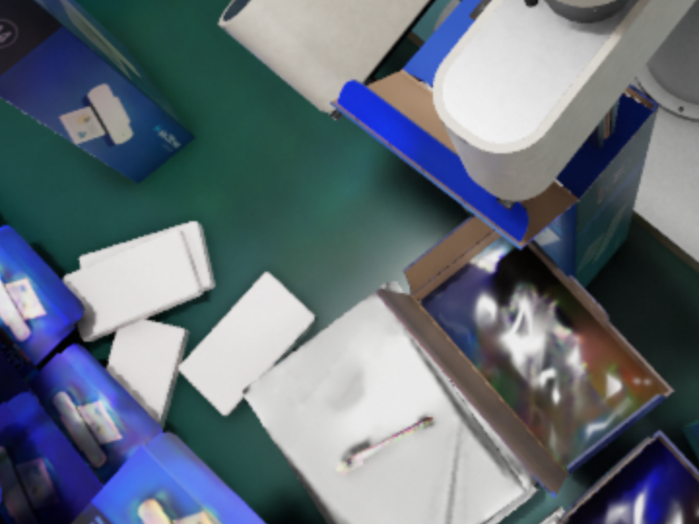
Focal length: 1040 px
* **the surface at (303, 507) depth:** 36.1 inches
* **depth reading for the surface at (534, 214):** 20.8 inches
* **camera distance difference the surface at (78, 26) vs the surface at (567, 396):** 11.0 inches
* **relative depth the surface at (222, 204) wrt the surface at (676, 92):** -8.2 inches
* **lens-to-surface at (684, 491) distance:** 20.8 inches
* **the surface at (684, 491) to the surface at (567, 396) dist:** 3.0 inches
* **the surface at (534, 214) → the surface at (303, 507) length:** 18.7 inches
